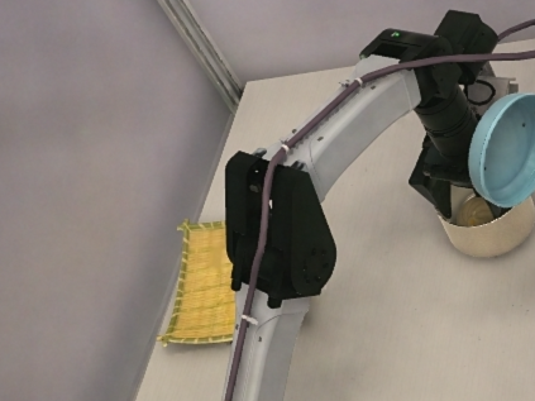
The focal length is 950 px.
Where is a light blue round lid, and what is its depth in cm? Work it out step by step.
Position in the image: (516, 160)
Edge pixels: (490, 201), (533, 93)
Size in pixels = sqrt((533 - 490)^2 + (201 - 93)^2) = 116 px
True size ≈ 11.1 cm
Depth = focal length * true size / size in pixels = 950 * 11.1 / 116 = 90.9 cm
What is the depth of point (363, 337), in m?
1.184
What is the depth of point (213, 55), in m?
1.560
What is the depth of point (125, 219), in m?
1.386
